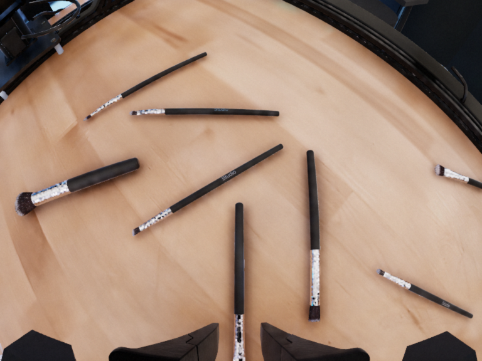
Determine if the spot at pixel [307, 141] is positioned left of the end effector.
No.
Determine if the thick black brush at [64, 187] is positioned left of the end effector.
Yes.
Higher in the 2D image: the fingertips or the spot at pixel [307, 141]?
The spot at pixel [307, 141].
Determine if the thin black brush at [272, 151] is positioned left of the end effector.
No.
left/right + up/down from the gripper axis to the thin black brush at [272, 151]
0.027 m to the right / 0.116 m up.
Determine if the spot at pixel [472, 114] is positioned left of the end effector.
No.
